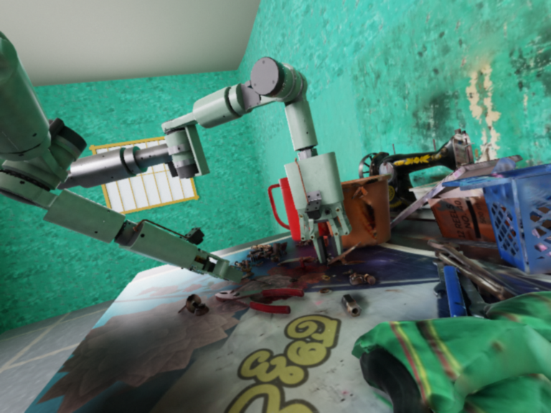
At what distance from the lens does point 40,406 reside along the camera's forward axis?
0.26 meters

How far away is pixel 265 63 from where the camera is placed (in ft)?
1.30

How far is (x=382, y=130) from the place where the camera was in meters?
1.26

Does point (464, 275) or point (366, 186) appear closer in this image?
point (464, 275)

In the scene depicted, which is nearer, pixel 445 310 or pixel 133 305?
pixel 445 310

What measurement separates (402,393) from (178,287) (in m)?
0.50

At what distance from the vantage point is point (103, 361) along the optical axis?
1.066ft

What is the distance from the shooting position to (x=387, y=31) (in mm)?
1126

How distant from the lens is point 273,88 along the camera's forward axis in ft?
1.30

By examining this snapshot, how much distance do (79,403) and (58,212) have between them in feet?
0.71

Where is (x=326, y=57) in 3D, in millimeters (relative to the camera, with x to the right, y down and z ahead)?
(332, -981, 1671)

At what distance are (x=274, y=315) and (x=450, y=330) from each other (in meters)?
0.22

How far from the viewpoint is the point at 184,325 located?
1.230 feet

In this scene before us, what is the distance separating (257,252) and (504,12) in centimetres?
98.1

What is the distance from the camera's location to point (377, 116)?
4.195 ft

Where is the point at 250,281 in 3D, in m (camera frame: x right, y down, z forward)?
(-0.048, 0.146, 0.497)

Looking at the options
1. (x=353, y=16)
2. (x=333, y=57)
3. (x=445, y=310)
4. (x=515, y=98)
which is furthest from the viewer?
(x=333, y=57)
